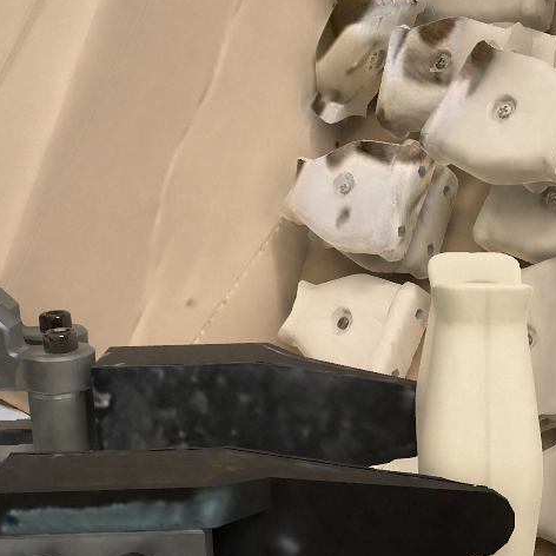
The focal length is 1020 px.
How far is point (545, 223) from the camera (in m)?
0.288
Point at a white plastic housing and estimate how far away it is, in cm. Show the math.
Location: (477, 305)
Opposite edges: (417, 444), (541, 444)
Span in the image = 541 - 417 = 124 px
True span ~ 1.5 cm
Depth = focal length * true span / span in the image = 1020 * 1.5 / 124 = 12.3 cm
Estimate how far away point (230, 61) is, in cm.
32.4
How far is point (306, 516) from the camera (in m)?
0.117
